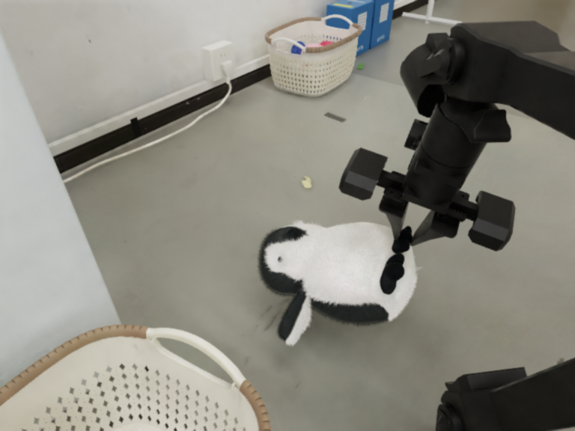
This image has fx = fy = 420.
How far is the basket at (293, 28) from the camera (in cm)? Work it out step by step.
Real span ~ 27.1 cm
Edges: (269, 60), (356, 52)
Span in pixels = sqrt((356 - 269)**2 + (60 - 52)**2) = 87 px
Depth = focal length * real span / span in pixels = 420 * 27.1 / 87 = 130.8 cm
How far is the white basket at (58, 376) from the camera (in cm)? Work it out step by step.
Real span ~ 20.4 cm
Edges: (14, 377), (244, 377)
Span in pixels = 244 - 14 = 230 px
Depth = focal length * real span / span in pixels = 420 * 20.4 / 230 = 37.3 cm
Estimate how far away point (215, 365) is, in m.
0.574
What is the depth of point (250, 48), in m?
1.278
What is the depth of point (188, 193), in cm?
88.5
